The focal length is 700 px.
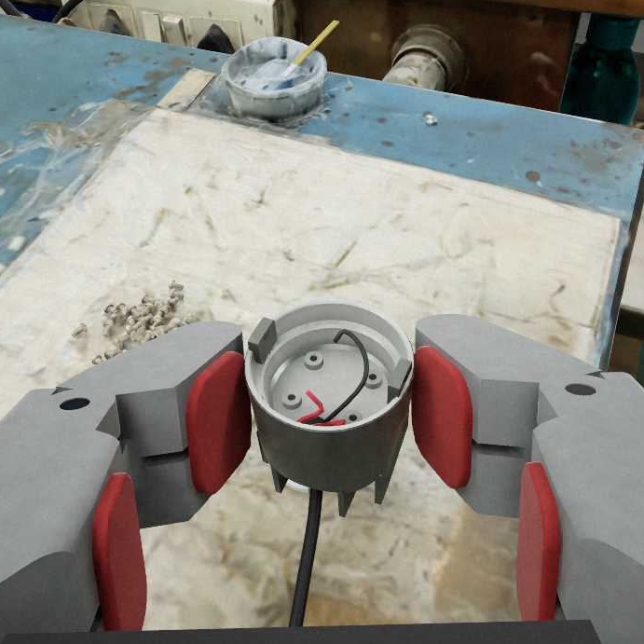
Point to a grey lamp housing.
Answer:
[335,414]

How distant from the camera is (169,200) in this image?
34.3 centimetres

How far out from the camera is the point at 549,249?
1.025 feet

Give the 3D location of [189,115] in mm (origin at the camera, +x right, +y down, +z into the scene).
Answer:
(-76, -118, 400)

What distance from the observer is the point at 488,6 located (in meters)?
0.586

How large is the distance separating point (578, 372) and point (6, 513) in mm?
115

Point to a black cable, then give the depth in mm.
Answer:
[60,15], 676 mm

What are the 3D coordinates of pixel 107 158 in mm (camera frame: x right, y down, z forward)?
(-113, -86, 370)

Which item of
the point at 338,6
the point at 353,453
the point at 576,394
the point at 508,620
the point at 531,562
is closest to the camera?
the point at 531,562

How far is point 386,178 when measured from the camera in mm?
346

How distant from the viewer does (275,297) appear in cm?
30.0

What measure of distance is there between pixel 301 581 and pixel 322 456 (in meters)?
0.033

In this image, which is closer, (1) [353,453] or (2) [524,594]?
(2) [524,594]

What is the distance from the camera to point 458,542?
0.225 m

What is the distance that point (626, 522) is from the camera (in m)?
0.098

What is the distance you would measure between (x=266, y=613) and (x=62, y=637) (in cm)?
17.9

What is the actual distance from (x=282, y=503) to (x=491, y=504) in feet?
0.313

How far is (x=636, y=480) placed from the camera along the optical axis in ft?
0.355

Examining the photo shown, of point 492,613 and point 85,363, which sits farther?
point 85,363
